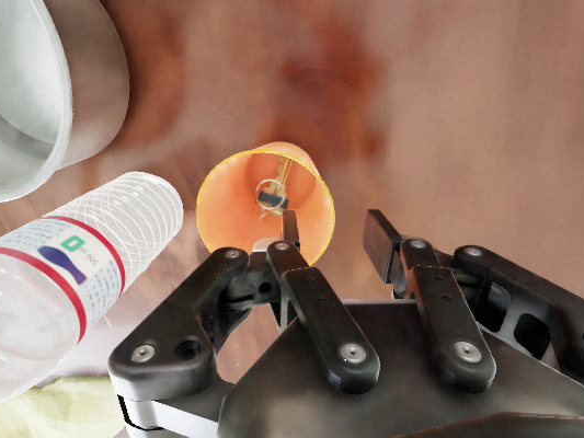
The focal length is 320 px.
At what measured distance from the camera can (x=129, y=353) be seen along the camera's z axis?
0.242ft

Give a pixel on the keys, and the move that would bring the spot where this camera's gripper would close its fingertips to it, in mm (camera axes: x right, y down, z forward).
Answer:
[276,191], offset (-31, -24, 68)

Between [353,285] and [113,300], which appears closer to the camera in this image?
[113,300]

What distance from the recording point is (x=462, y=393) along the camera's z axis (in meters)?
0.070

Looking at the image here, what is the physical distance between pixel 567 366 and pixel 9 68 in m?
0.346

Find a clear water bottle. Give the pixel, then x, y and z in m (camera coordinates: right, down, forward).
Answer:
(23, 330), at (-0.104, 0.043, 0.121)

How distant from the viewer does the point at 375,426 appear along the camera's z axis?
0.062 m

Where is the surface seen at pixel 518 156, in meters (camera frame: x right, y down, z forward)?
(0.162, -0.045, 0.234)

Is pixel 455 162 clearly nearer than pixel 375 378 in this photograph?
No

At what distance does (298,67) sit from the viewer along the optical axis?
0.221m

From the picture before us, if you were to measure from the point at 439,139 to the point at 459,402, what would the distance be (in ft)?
0.669

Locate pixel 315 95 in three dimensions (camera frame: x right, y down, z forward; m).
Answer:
(0.016, -0.087, 0.227)

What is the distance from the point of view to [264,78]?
0.738 feet

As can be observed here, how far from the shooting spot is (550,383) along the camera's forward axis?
7.3 centimetres

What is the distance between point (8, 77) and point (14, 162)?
63 mm

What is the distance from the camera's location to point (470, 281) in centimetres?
12.0

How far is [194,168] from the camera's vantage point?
10.05 inches

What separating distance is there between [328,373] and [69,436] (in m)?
0.476

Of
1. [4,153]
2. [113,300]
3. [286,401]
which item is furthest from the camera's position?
[4,153]
